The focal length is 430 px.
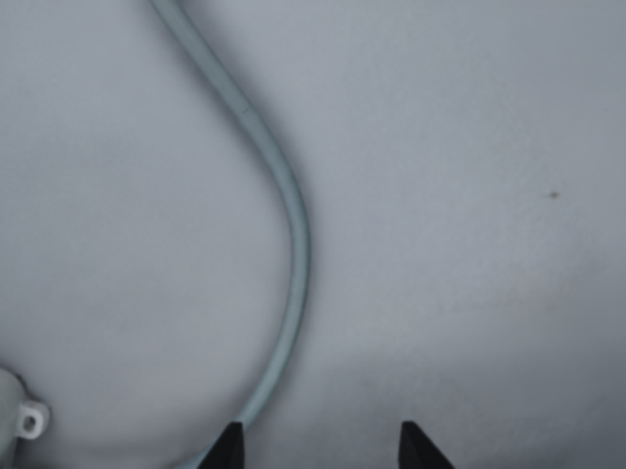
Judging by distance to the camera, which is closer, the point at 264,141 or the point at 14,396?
the point at 264,141

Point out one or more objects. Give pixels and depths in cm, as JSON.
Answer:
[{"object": "grey power cord", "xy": [303, 255], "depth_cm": 14.8}]

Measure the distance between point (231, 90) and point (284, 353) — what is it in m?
0.09

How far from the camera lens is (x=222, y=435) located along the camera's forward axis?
10.1cm

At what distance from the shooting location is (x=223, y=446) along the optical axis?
0.317 feet

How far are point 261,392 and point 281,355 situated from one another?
0.01 metres

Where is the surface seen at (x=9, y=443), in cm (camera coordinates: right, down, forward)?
(-11.3, 7.8, 15.8)

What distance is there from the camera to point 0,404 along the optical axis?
148 mm

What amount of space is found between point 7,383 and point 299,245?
0.385ft

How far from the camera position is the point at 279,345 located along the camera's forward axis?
15.3 centimetres

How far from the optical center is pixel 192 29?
12.2 centimetres

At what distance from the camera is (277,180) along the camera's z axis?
0.460ft

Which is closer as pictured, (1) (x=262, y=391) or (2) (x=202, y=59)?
(2) (x=202, y=59)

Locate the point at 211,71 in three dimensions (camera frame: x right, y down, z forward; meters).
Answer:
(-0.030, -0.048, 0.125)

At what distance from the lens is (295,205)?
0.468ft

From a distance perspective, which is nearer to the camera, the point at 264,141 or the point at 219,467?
the point at 219,467

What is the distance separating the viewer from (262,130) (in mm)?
134

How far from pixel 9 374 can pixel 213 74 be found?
13.3cm
